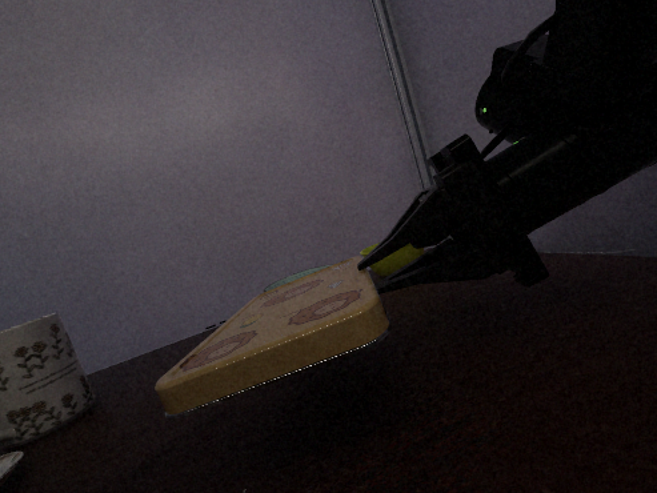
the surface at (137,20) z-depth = 61.6 cm
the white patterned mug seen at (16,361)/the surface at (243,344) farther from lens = The white patterned mug seen at (16,361)
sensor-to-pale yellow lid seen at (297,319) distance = 17.1 cm
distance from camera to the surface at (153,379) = 41.8 cm
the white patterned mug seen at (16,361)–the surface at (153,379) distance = 13.9 cm
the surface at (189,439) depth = 24.6 cm
